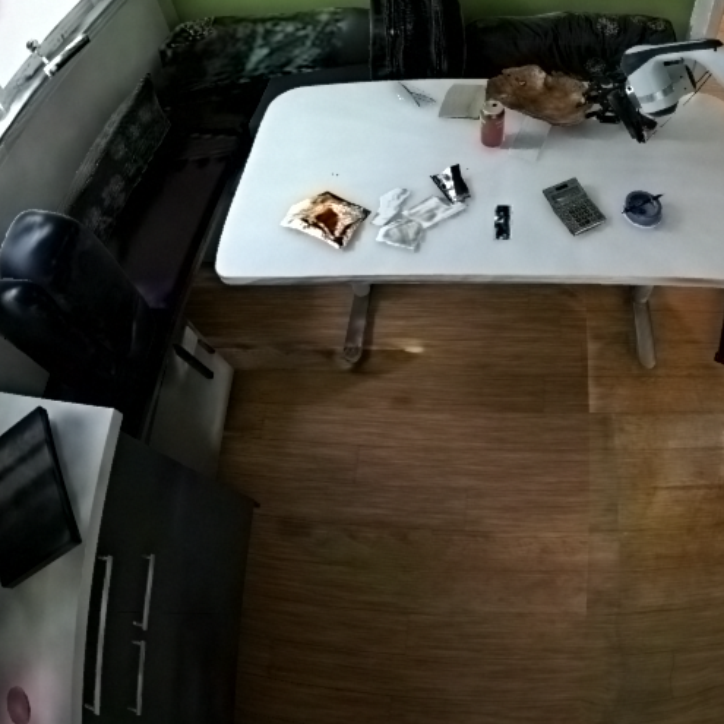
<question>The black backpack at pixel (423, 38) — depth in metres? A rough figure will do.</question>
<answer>1.6 m</answer>
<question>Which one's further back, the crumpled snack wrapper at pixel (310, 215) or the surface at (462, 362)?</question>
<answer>the surface at (462, 362)</answer>
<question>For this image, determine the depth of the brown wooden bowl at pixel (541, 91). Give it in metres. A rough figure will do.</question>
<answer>1.4 m</answer>
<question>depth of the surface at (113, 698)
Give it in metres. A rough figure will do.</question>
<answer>0.9 m</answer>
